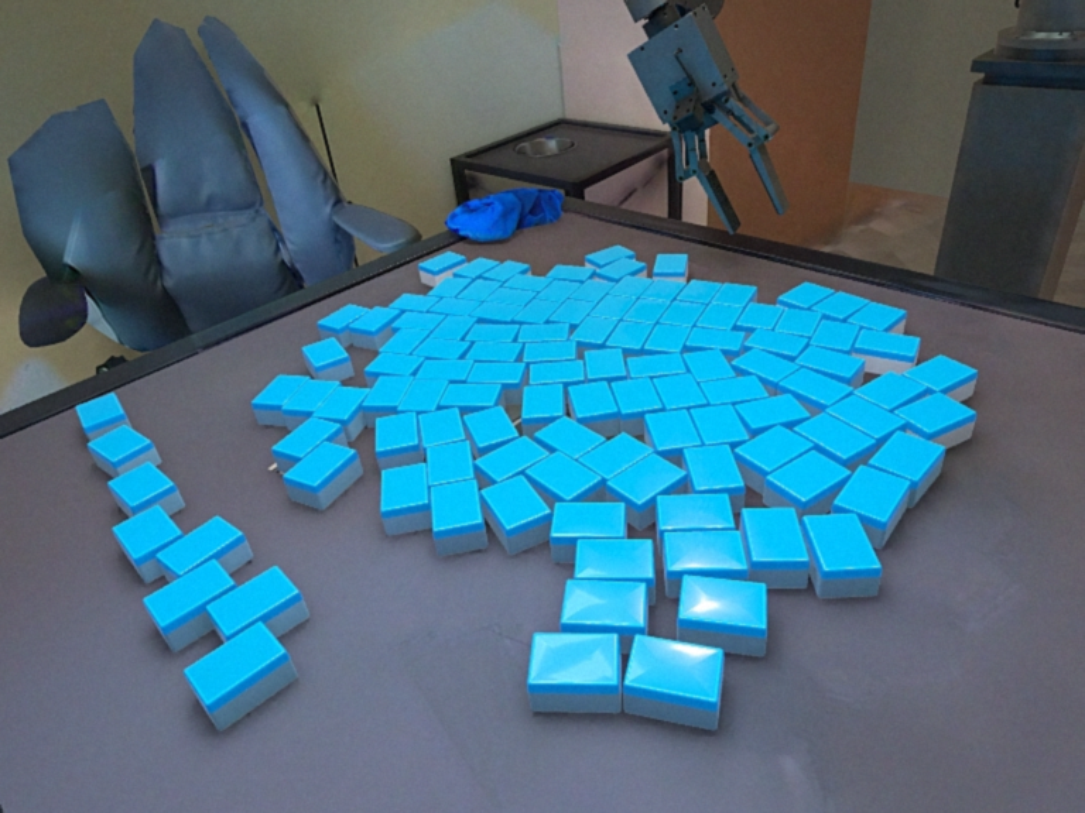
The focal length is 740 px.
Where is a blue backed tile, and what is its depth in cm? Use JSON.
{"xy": [226, 685], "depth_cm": 42.8}
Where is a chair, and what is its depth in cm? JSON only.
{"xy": [81, 253], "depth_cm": 133.8}
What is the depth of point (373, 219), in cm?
147.3
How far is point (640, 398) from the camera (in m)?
0.632
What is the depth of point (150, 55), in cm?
124.2
